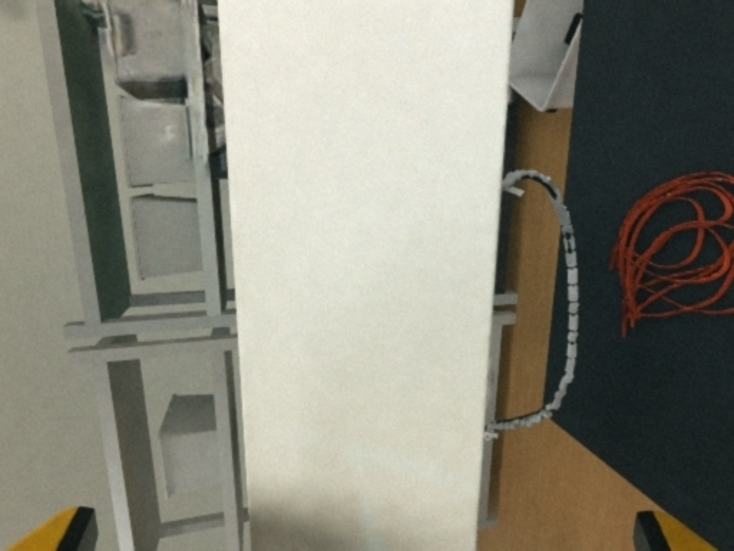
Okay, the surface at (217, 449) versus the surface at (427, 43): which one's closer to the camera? the surface at (427, 43)
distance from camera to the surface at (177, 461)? About 175.3 cm from the camera.
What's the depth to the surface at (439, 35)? Roughly 8.6 cm from the viewpoint.
